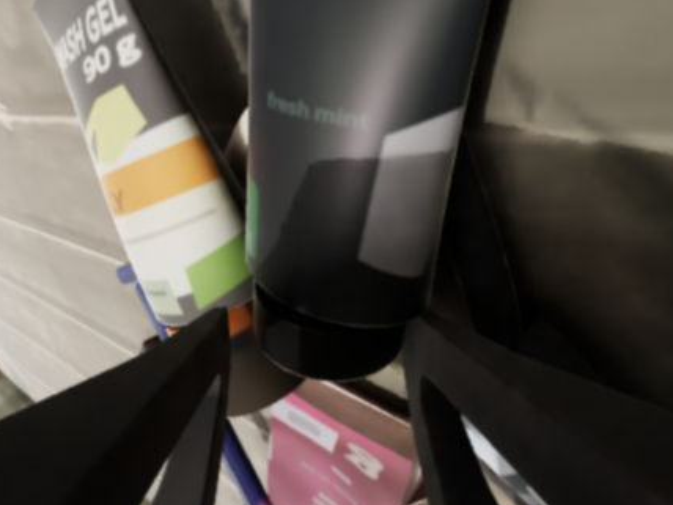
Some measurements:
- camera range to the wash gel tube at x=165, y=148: 10.6 cm
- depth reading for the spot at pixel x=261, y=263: 10.0 cm
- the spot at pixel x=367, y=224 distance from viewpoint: 8.5 cm
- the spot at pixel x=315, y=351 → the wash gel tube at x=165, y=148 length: 5.3 cm
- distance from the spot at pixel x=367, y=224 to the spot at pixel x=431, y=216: 1.1 cm
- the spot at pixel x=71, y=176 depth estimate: 21.4 cm
